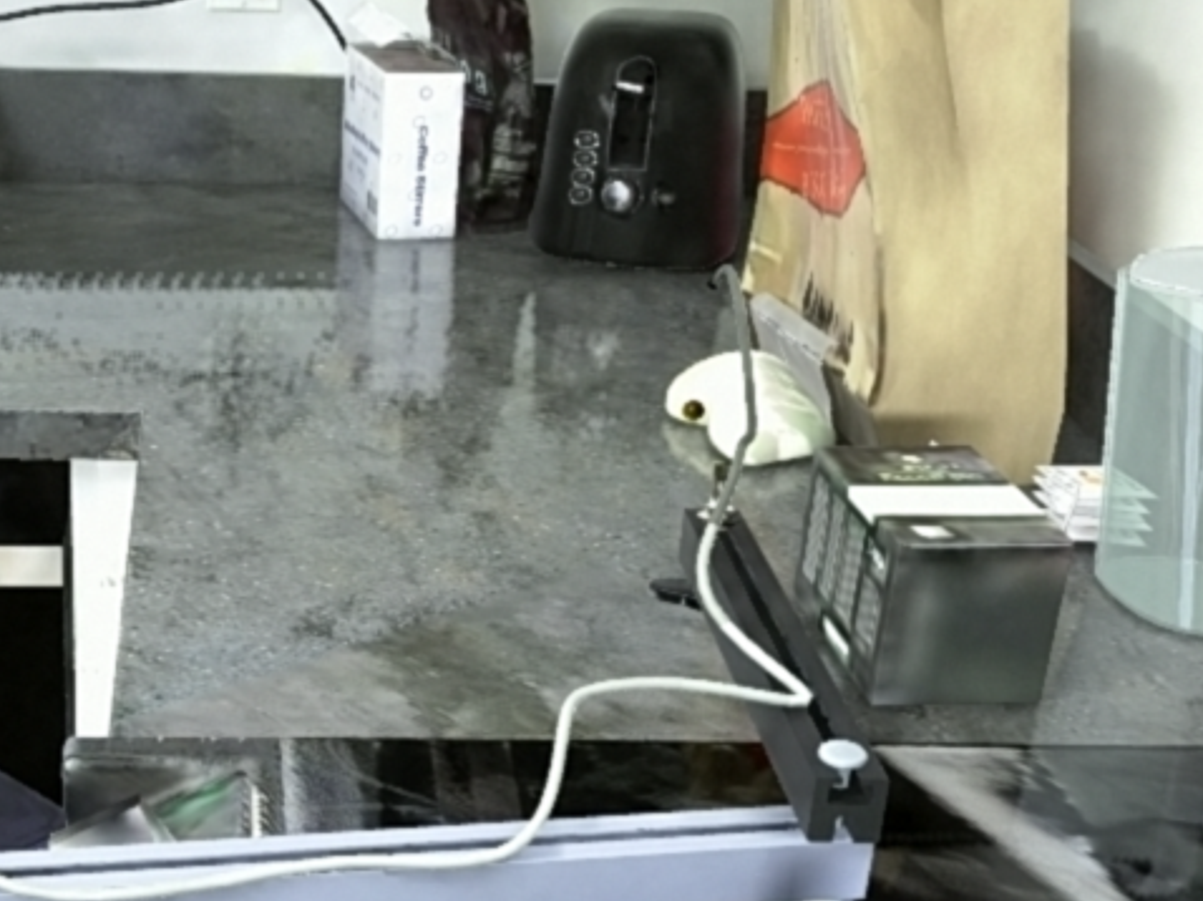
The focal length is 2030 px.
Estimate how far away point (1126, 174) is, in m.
1.365
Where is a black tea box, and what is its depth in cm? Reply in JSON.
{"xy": [897, 542], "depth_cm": 96.2}
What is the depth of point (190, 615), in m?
1.063
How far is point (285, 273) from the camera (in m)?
1.648
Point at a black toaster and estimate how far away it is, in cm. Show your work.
Pixel: (648, 96)
Edge pixels: (549, 128), (744, 146)
Size in the image = sqrt((744 - 549)^2 + (146 - 128)^2) = 196 px
Physical size: about 17.0 cm
Distance from the camera = focal length * physical size / size in the image = 2030 * 17.0 / 196 = 176.1 cm
